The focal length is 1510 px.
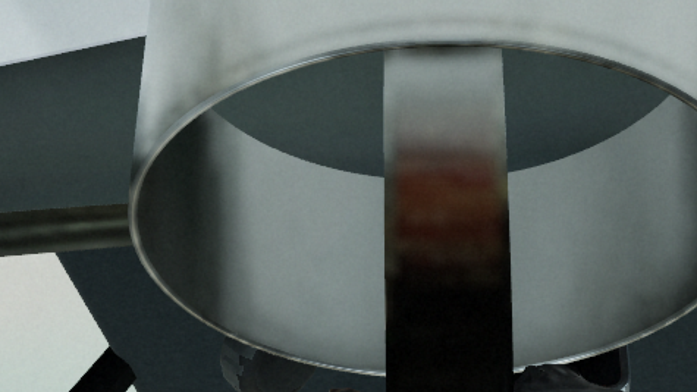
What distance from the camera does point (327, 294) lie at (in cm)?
21.5

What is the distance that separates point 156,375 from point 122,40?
1.674ft

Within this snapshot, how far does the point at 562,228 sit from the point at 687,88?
0.063 metres

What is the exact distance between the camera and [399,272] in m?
0.141

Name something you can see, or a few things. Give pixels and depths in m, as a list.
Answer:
- large biscuit cutter [619,262]: 0.208 m

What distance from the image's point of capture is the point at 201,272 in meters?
0.201

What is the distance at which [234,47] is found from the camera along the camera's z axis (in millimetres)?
160

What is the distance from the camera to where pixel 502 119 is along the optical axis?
0.480 ft

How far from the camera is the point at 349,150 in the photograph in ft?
1.097

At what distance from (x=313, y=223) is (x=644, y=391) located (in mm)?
611

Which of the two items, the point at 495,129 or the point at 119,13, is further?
the point at 119,13

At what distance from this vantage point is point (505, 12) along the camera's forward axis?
0.152 metres

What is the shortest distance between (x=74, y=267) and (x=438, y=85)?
0.577 metres

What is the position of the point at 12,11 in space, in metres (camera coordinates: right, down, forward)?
(-0.063, -0.035, 0.286)

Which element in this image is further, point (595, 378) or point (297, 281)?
point (595, 378)

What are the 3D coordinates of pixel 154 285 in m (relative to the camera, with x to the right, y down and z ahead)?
(-0.092, 0.042, 0.717)

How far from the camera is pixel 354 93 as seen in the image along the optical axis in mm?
317

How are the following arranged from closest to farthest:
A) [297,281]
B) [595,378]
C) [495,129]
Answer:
[495,129]
[297,281]
[595,378]
